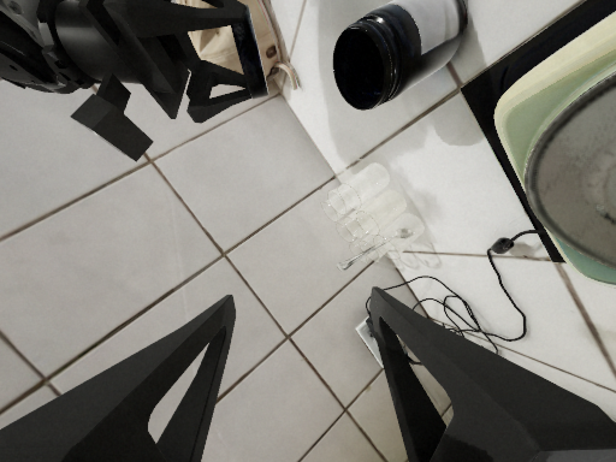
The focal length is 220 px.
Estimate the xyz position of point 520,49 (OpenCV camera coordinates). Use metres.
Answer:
(0.158, -0.135, 0.166)

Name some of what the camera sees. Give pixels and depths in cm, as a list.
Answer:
- black cable (502, 248): 23.9 cm
- clear cylindrical container (397, 236): 34.2 cm

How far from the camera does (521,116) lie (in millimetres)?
142

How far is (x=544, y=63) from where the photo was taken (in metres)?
0.128

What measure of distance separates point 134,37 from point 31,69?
0.125m

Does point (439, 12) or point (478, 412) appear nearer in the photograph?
point (478, 412)

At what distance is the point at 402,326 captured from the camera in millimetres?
80

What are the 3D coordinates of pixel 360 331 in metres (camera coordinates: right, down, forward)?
(0.111, 0.214, 0.474)

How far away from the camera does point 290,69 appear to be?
0.378 meters

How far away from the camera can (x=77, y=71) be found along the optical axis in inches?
7.93

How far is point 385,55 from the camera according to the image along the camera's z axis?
6.03 inches

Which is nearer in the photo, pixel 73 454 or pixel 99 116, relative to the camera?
pixel 73 454

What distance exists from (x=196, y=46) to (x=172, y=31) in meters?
0.255

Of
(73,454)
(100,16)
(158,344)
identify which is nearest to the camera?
(73,454)

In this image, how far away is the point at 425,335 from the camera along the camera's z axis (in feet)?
0.220

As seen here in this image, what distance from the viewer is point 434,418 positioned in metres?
0.080

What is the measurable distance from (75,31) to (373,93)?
254mm

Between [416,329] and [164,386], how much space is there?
76 mm
